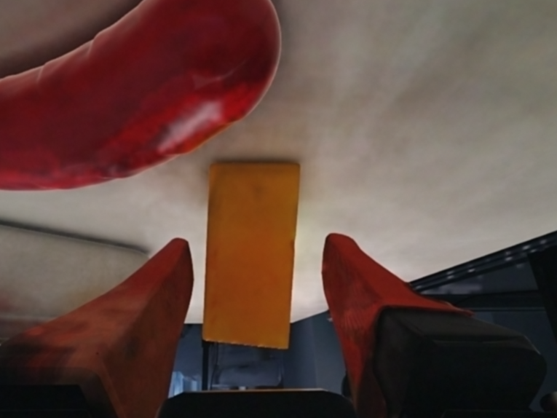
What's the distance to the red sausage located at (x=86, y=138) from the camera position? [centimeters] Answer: 5.8 cm.
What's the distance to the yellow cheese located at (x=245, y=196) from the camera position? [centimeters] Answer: 11.5 cm.
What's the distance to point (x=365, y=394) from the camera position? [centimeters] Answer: 7.8 cm.
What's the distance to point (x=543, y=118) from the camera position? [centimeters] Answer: 10.8 cm.
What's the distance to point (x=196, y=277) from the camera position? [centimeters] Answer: 30.1 cm.
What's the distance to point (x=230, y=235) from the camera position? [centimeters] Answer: 11.4 cm.
